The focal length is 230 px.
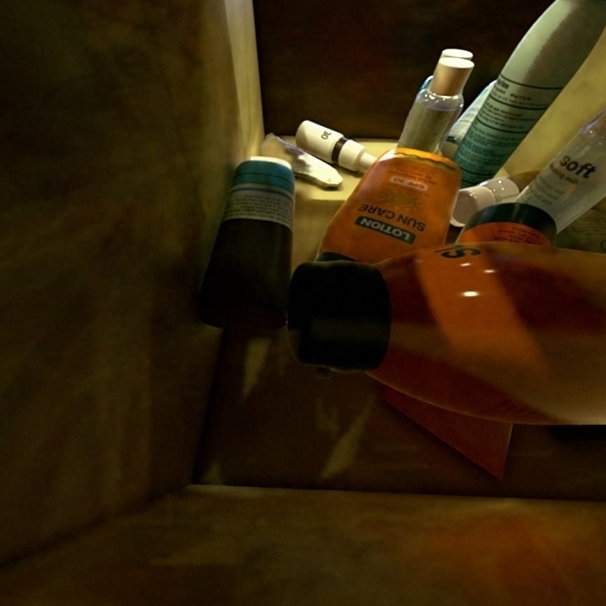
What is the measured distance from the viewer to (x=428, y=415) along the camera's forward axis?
11.9cm

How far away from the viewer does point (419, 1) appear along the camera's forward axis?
0.180 meters

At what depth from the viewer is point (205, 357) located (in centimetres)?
11.8

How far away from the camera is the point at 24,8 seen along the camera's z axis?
3.0cm

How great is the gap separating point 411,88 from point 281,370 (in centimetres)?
31.4

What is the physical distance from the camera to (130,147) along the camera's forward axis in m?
0.055

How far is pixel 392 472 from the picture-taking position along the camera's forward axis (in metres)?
0.119

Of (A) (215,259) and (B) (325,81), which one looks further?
(B) (325,81)

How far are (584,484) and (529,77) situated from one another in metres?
0.229

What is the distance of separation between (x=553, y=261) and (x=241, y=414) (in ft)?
0.436

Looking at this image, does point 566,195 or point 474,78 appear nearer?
point 566,195

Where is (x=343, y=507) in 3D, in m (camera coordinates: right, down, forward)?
(0.012, 0.066, 0.085)

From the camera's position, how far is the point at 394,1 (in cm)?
17.9

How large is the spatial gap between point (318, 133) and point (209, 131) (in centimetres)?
16.6

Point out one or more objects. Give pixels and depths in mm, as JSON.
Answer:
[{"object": "translucent bottle", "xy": [584, 177], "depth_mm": 132}, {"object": "small white bottle", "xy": [313, 137], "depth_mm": 229}, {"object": "dark container", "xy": [237, 288], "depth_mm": 99}, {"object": "orange bottle", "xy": [493, 298], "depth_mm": 57}, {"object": "pale teal bottle", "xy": [526, 83], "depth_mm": 146}]

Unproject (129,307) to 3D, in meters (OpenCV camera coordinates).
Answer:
(-0.047, 0.000, 0.060)

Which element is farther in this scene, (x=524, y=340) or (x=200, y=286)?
(x=200, y=286)

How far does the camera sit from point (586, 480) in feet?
0.407
